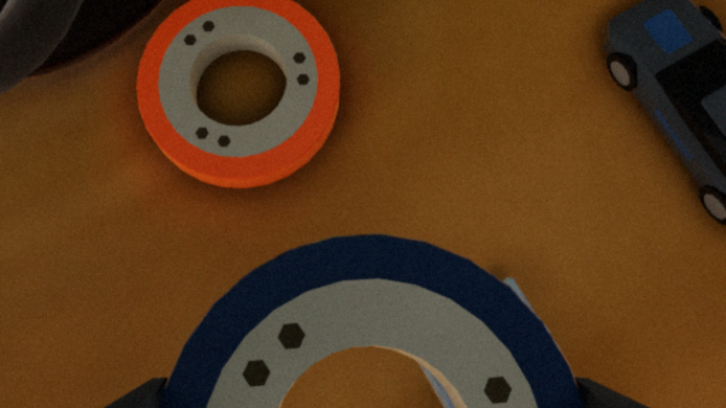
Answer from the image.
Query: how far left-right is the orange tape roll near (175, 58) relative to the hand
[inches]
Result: left by 1.8
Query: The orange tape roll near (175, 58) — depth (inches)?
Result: 8.5
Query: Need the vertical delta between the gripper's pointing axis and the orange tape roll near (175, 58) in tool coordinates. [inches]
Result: up by 1.5
